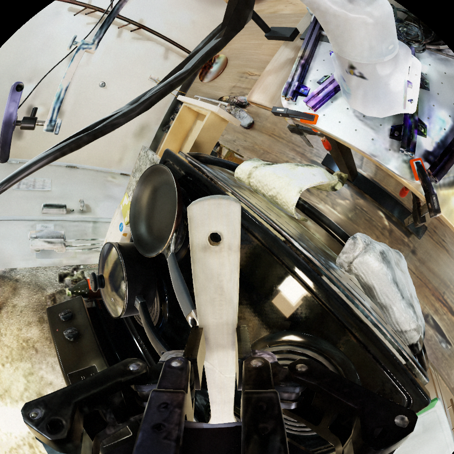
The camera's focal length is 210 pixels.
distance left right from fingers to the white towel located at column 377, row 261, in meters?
right: 0.237 meters
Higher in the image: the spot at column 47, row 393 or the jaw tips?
the jaw tips
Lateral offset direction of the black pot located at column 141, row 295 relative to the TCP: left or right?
left
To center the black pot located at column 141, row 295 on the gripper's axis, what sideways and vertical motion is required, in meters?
left: 0.194 meters, down: 0.088 meters
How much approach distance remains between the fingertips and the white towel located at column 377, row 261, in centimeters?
13.9 centimeters
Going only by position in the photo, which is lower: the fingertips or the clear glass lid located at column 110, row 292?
the fingertips
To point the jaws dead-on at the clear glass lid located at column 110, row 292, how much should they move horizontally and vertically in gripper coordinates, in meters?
left: 0.275 meters, down: 0.083 meters
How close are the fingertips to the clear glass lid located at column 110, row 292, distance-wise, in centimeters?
43.1 centimeters
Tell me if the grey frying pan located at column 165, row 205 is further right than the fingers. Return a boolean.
false
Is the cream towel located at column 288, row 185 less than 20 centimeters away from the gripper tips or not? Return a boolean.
false
